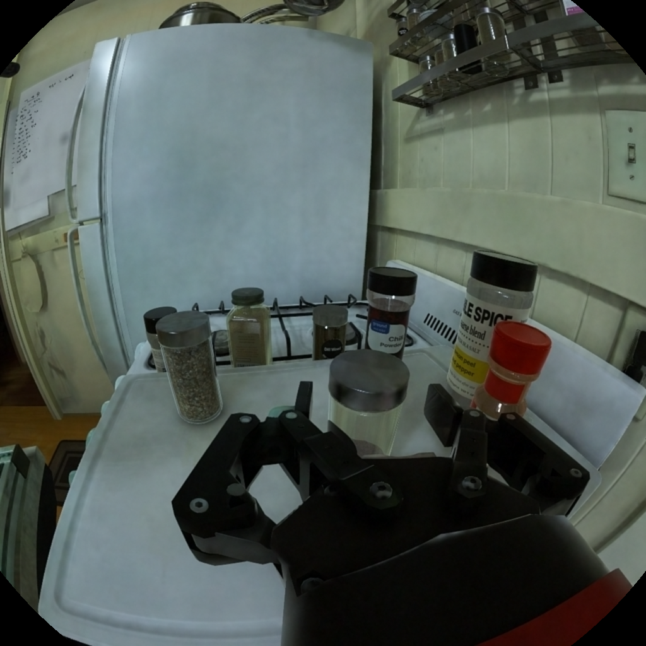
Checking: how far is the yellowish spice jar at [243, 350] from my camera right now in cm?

34.5 centimeters

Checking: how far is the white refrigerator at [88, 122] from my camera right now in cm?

36.5 centimeters

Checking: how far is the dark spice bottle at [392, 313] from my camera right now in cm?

25.7 centimeters

